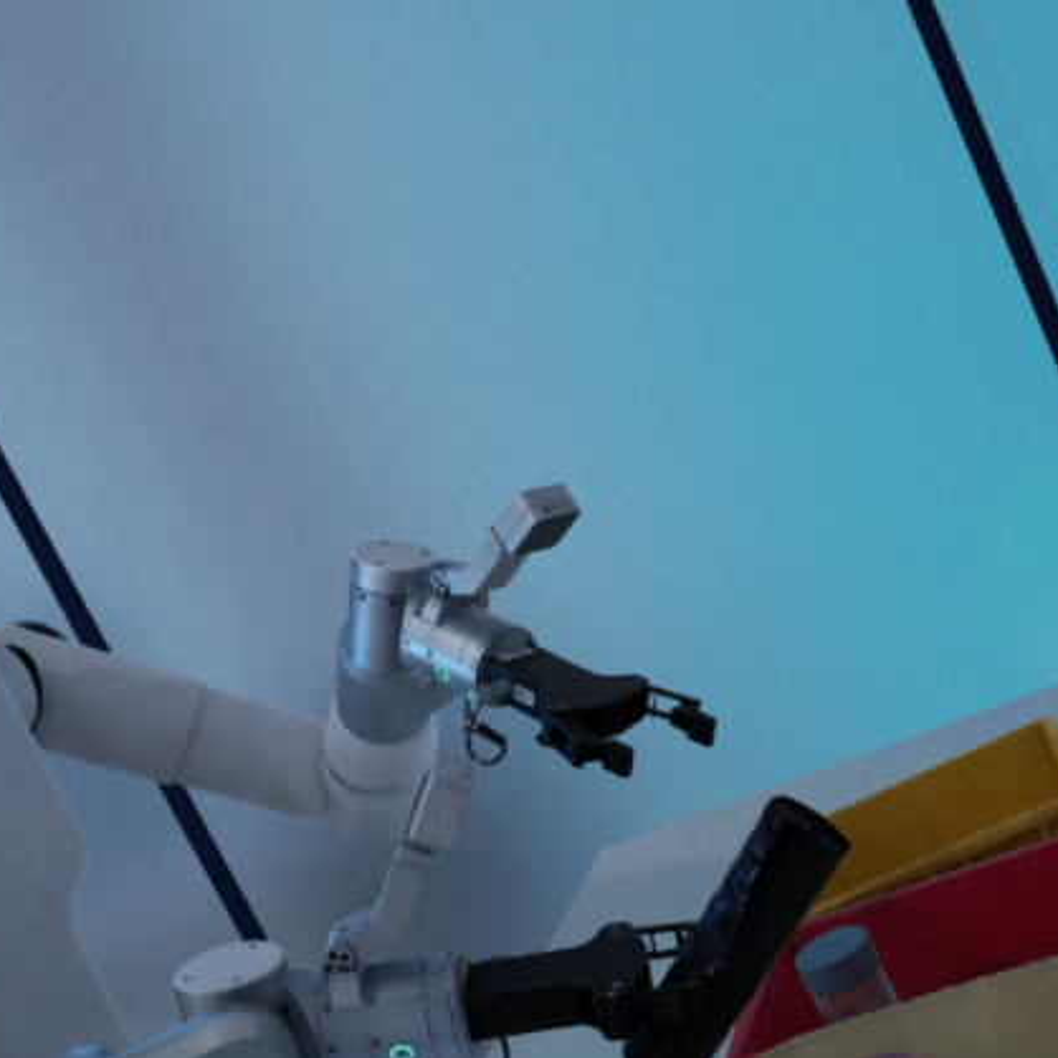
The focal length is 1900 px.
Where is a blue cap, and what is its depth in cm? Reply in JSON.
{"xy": [854, 965], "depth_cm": 117.1}
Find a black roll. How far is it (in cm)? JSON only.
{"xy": [778, 851], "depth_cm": 98.3}
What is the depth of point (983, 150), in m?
1.789
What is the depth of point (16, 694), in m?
1.457
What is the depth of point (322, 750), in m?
1.566
